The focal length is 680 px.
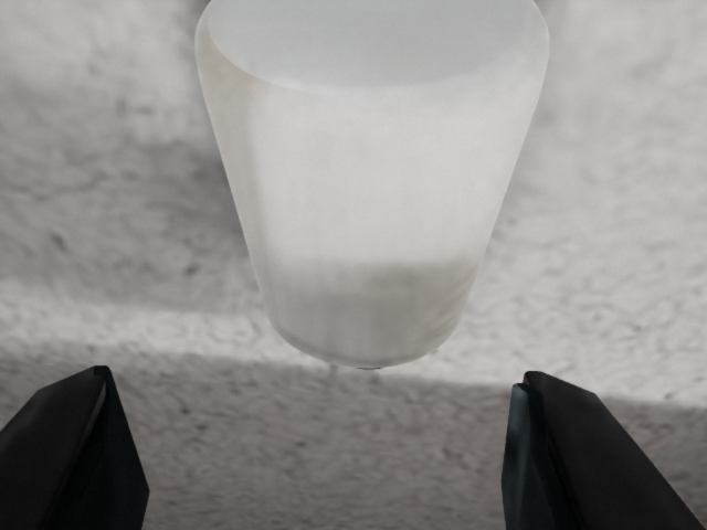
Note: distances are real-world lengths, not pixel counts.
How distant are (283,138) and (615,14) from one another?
0.229 feet

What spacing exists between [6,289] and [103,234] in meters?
0.035

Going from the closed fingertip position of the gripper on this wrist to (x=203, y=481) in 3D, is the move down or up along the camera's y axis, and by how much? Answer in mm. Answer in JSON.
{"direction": "down", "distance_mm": 47}

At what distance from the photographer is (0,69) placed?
0.132 m

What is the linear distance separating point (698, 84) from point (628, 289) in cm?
5.2

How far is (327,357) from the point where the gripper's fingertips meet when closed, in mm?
24

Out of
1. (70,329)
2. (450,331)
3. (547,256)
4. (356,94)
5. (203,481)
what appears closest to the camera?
(356,94)

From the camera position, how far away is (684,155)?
0.443ft

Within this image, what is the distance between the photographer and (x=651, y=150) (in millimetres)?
135

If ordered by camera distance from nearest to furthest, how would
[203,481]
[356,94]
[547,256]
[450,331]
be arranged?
[356,94] < [450,331] < [547,256] < [203,481]

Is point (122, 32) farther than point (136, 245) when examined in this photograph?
No

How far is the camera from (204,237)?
15.7 cm

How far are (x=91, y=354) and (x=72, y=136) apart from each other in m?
0.070

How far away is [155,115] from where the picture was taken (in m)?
0.137

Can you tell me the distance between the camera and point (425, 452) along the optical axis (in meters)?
0.207

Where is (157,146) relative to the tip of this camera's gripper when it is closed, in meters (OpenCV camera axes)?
(-0.037, -0.050, 0.042)

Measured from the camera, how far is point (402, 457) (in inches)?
8.27

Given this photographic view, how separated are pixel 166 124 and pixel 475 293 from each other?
0.262ft

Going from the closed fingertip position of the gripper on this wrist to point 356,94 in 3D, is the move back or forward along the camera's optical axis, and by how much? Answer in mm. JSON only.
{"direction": "back", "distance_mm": 20}

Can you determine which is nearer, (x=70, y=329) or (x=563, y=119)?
(x=563, y=119)

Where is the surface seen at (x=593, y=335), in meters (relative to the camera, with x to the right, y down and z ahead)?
(0.060, 0.017, 0.170)

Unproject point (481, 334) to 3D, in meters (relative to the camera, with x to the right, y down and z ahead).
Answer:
(0.032, 0.017, 0.172)

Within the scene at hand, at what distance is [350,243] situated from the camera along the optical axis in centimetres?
9.5

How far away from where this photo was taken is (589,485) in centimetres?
7.6

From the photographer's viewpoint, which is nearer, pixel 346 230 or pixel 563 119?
pixel 346 230

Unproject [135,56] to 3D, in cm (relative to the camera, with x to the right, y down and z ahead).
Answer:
(-4.1, -3.9, 12.9)

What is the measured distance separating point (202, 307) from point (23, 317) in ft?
0.160
